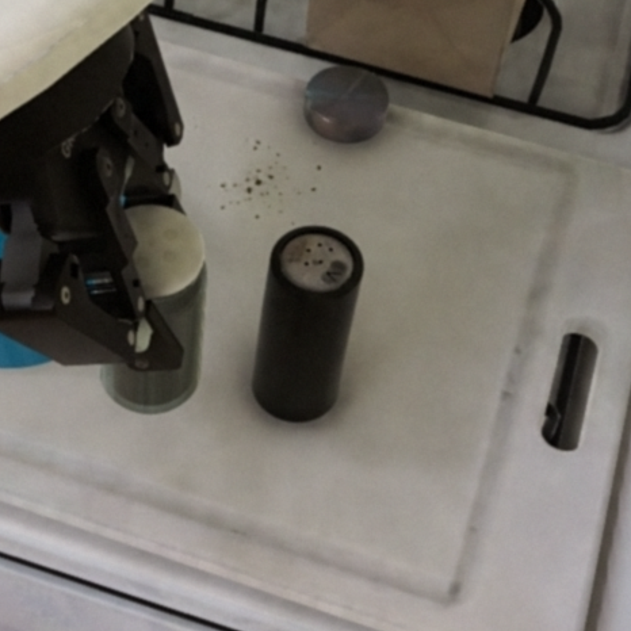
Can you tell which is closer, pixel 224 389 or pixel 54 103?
pixel 54 103

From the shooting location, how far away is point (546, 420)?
2.016ft

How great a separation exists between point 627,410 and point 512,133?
0.210 meters

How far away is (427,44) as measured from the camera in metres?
0.706

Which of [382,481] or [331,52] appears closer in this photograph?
[382,481]

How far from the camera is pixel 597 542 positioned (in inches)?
21.75

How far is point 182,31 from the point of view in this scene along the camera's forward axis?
0.772 m

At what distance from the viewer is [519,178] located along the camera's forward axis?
0.671m

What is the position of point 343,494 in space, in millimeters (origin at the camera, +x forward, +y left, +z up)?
(552, -12, -79)

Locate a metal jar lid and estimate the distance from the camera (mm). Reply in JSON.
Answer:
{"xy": [347, 102], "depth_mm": 670}

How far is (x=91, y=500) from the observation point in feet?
1.766

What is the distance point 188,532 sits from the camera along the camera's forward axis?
0.534m

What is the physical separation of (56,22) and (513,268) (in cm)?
38.8

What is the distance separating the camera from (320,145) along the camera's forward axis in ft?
2.200

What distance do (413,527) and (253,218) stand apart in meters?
0.183

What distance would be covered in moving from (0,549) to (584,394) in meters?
0.299

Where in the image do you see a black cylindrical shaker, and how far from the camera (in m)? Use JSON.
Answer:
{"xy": [291, 362], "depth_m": 0.532}

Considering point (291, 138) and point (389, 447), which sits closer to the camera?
point (389, 447)

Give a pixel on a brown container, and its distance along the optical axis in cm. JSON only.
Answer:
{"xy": [428, 27], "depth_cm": 69.6}

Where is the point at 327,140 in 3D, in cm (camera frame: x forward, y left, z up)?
(67.3, -0.6, 9.3)
